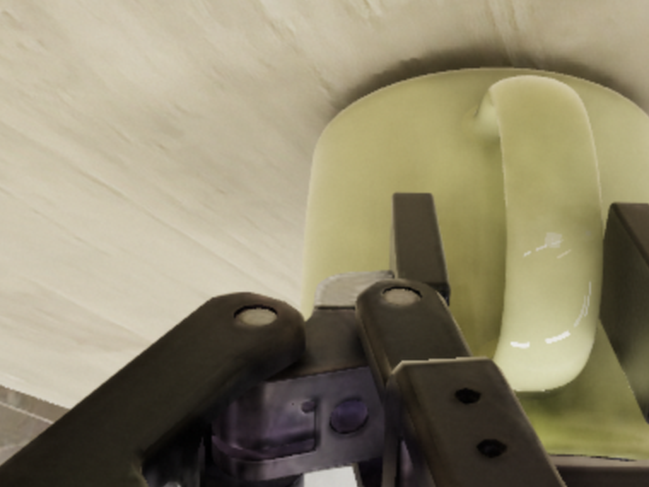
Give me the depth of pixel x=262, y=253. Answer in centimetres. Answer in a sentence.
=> I'd say 33.5 cm.
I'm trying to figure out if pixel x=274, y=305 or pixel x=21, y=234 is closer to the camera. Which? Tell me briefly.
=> Should be pixel x=274, y=305.
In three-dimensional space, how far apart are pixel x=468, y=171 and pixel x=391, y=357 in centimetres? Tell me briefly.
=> Roughly 9.1 cm.
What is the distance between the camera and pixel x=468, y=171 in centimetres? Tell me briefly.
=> About 20.1 cm.
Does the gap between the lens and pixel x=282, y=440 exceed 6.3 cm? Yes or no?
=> Yes
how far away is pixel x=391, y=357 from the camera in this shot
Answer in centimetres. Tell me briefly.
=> Close to 11.7 cm.
